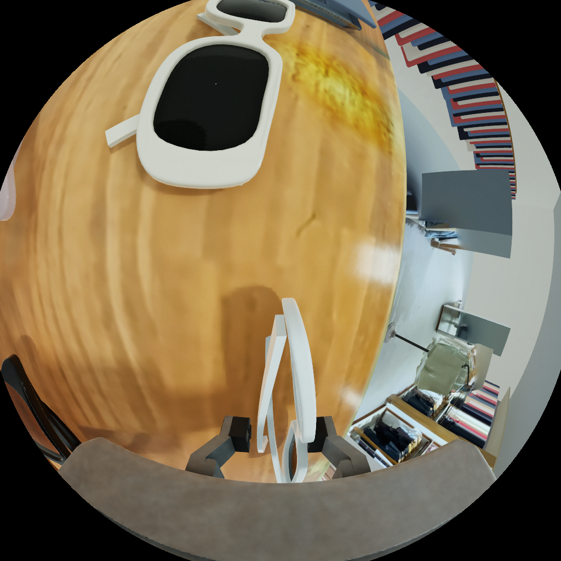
- distance from camera to the white rectangular sunglasses located at 305,405: 64 mm
- the spot at 274,450 depth value: 90 mm
- the cream rectangular sunglasses located at 234,76 distance from viewpoint: 45 mm
- distance camera to the spot at 301,327: 64 mm
- viewer distance to the spot at 239,135: 57 mm
- sensor-to-spot at 233,436 distance: 82 mm
- the spot at 224,181/the spot at 312,449 closer to camera: the spot at 224,181
